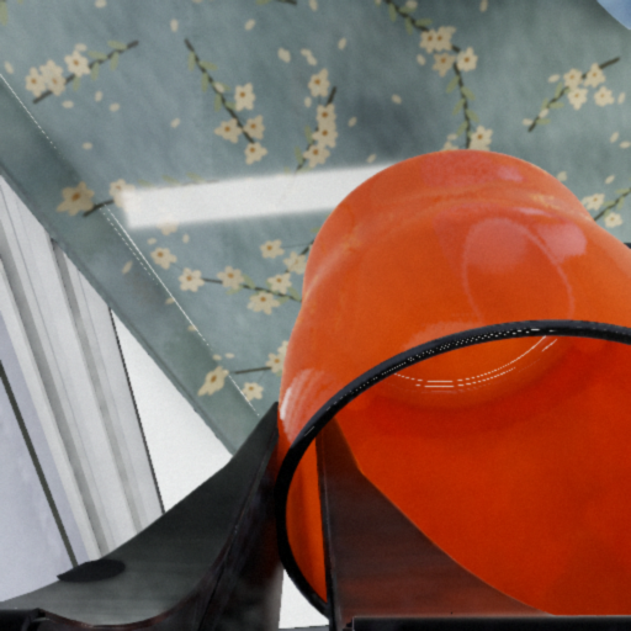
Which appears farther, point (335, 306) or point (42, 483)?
point (42, 483)

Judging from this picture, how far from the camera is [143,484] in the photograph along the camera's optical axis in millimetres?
397

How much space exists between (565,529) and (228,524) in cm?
10.5

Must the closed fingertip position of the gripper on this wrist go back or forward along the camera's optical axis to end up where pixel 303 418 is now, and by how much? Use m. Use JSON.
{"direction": "back", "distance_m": 0.030}

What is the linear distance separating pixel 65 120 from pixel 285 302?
0.398ft

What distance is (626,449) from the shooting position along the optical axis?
16.0 cm

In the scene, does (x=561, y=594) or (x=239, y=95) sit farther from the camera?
(x=239, y=95)

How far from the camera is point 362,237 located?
142 millimetres

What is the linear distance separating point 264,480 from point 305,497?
4.3 cm

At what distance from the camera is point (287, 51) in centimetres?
26.5

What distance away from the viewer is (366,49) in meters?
0.266

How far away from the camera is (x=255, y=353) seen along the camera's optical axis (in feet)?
1.091

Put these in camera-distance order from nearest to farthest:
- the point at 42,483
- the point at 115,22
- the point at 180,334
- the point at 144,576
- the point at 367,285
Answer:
the point at 144,576 → the point at 367,285 → the point at 115,22 → the point at 180,334 → the point at 42,483

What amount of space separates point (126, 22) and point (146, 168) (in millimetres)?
56

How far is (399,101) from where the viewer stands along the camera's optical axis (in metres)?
0.276

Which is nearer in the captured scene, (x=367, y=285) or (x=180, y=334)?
(x=367, y=285)

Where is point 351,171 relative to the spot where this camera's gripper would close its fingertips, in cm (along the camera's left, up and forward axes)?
(-1.9, 7.7, 14.9)

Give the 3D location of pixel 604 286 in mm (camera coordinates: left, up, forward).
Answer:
(-45, 4, 106)

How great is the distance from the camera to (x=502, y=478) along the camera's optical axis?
0.179 metres

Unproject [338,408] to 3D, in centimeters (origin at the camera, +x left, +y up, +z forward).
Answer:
(-0.4, -1.4, 10.5)

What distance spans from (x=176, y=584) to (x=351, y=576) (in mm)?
18

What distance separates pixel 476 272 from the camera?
0.359 feet

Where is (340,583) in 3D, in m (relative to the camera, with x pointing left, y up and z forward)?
(-0.003, -0.027, 0.068)

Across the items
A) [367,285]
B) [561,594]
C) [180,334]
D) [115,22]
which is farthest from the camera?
[180,334]

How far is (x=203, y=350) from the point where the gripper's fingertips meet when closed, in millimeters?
195

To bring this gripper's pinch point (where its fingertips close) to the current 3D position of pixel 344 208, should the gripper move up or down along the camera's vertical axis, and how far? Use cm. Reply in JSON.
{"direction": "up", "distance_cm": 4.3}
